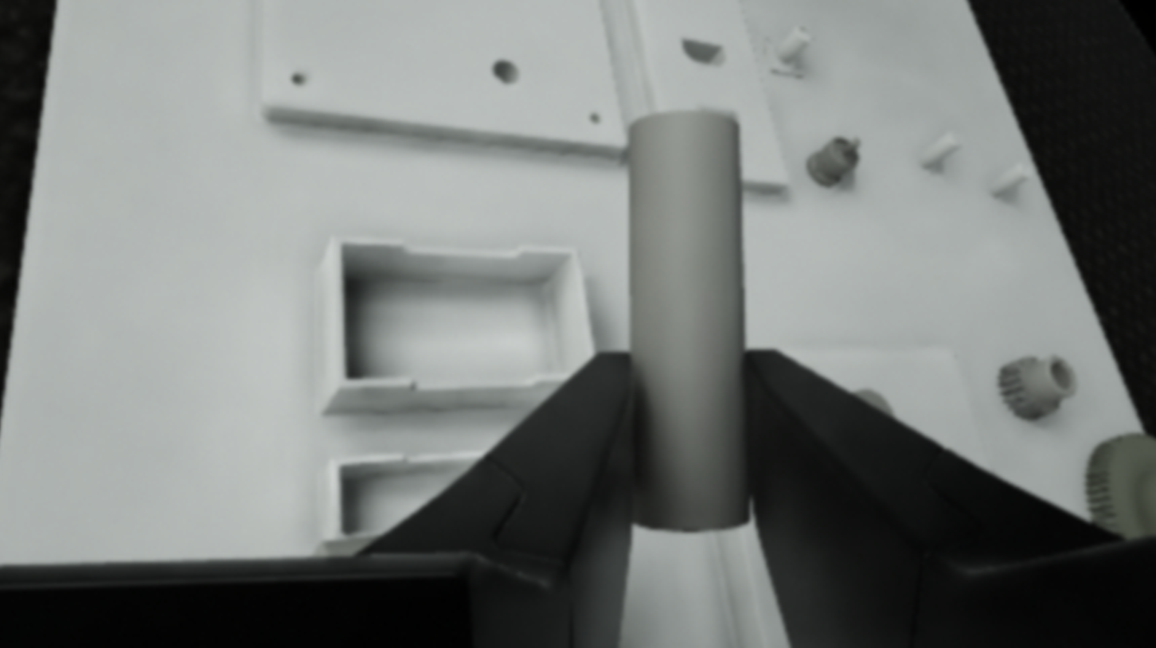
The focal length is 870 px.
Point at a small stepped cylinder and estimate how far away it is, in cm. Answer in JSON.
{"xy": [832, 154], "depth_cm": 32.3}
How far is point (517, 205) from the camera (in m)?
0.265
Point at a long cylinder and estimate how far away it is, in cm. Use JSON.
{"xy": [700, 479], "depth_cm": 9.9}
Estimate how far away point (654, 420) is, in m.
0.102
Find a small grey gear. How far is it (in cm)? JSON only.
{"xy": [1025, 383], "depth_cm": 32.3}
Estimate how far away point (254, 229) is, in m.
0.223
